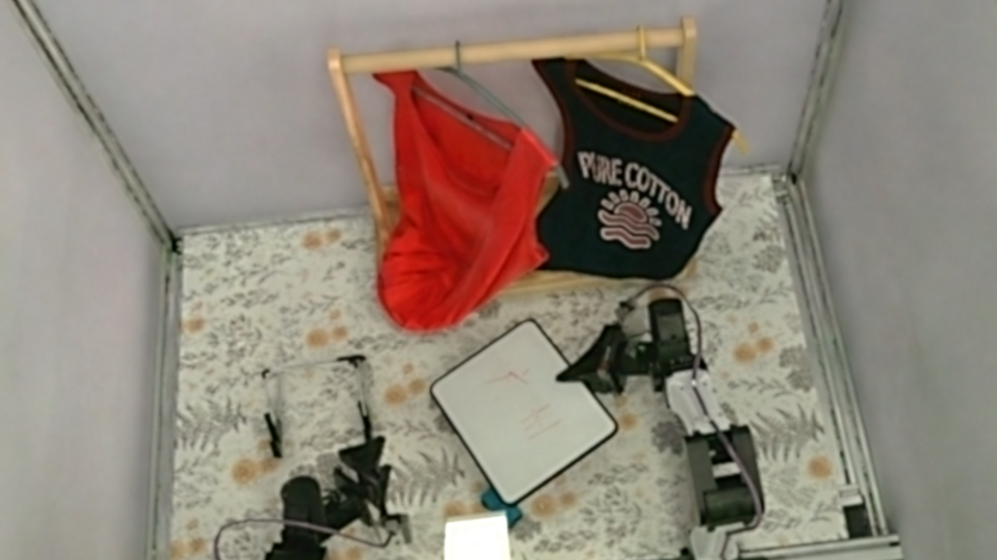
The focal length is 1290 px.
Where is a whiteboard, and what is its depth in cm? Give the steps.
Pixel: (524, 402)
Edges: (466, 449), (562, 383)
Span in pixels = sqrt((562 - 466)^2 + (449 - 383)^2) = 116 px
Real span: about 18.4 cm
Depth = focal length * real span / span in pixels = 1290 * 18.4 / 116 = 204.6 cm
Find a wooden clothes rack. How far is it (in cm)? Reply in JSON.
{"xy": [384, 212], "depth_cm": 221.9}
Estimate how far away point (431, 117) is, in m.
2.11
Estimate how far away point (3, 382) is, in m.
1.67
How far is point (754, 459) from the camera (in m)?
1.72
